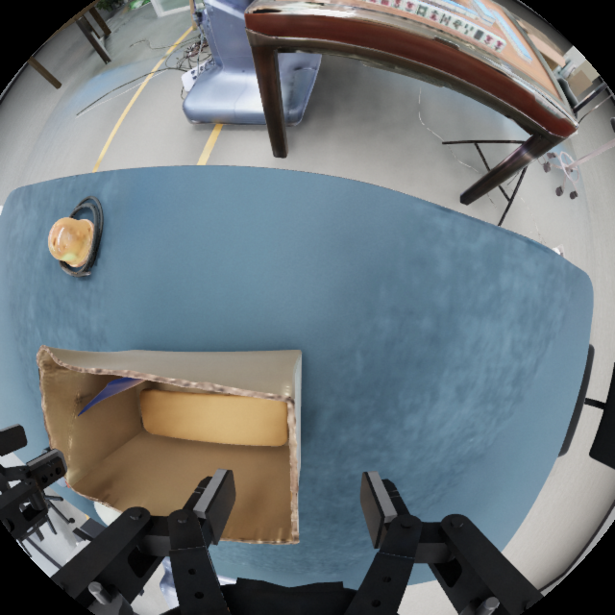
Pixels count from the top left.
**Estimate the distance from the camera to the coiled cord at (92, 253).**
~10.8 in

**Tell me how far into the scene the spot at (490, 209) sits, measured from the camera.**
~41.4 in

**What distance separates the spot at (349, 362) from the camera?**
~11.4 in

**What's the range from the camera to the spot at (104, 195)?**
~11.4 in

